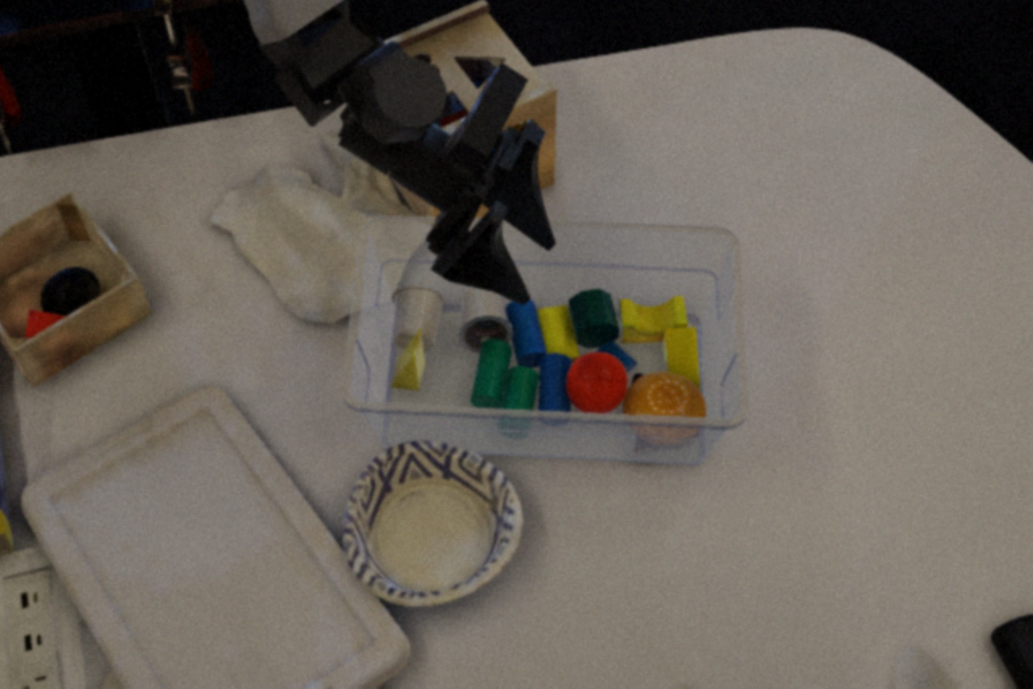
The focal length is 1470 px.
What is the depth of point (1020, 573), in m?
1.208
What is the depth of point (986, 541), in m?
1.227
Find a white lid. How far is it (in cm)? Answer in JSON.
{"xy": [209, 511], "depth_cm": 126.9}
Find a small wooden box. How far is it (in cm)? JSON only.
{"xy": [34, 246], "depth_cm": 144.5}
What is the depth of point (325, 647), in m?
1.176
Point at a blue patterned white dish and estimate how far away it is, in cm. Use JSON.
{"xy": [453, 521], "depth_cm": 126.4}
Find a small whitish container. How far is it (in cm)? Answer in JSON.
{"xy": [422, 301], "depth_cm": 135.2}
